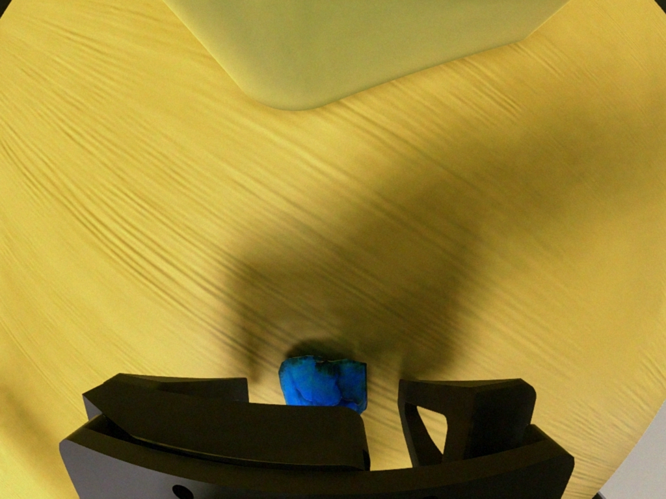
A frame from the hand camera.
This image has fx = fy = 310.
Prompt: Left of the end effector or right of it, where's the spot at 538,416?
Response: right

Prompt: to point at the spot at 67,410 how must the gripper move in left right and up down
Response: Adjust 198mm left and 56mm down.

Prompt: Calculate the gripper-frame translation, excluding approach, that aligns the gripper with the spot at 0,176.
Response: Move the gripper 261mm left and 127mm up.

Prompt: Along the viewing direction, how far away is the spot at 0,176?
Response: I'd estimate 144mm.

